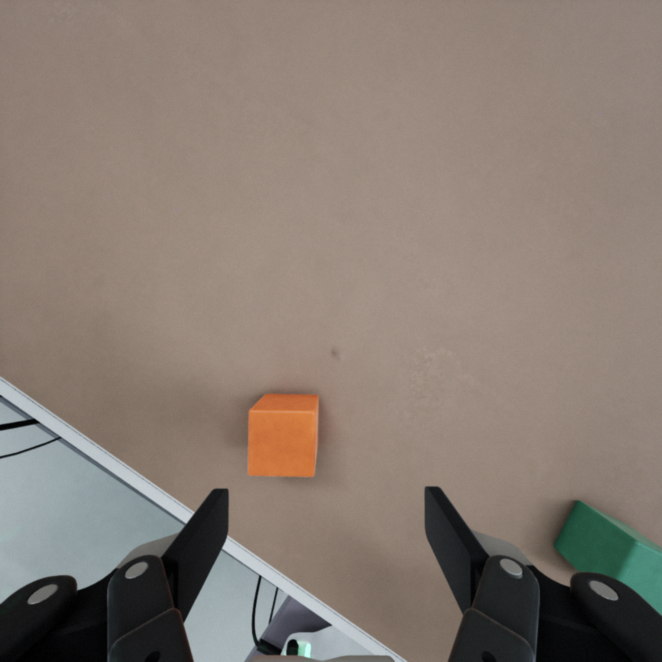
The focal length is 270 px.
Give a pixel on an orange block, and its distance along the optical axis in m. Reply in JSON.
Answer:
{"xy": [278, 438], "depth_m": 0.195}

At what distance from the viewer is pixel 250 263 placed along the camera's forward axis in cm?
24.4

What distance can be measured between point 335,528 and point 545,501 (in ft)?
0.642

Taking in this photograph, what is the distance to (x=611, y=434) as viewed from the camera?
0.245 m

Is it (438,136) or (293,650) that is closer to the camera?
(438,136)

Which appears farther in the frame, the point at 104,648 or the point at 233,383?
the point at 233,383

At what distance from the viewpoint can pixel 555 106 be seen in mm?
242

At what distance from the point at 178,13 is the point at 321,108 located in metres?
0.156

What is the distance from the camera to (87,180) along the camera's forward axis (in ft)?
0.799

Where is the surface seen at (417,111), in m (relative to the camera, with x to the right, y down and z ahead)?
(0.079, -0.201, 0.242)

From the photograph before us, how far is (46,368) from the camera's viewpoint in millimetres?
245

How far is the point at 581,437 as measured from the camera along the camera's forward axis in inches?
9.65

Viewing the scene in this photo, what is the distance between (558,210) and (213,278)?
12.74 inches

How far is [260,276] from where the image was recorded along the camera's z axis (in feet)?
0.801

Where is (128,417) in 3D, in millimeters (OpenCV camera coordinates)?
(-187, 80, 246)

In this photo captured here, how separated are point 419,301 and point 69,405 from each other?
13.27 inches

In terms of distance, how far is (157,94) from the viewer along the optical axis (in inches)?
9.55
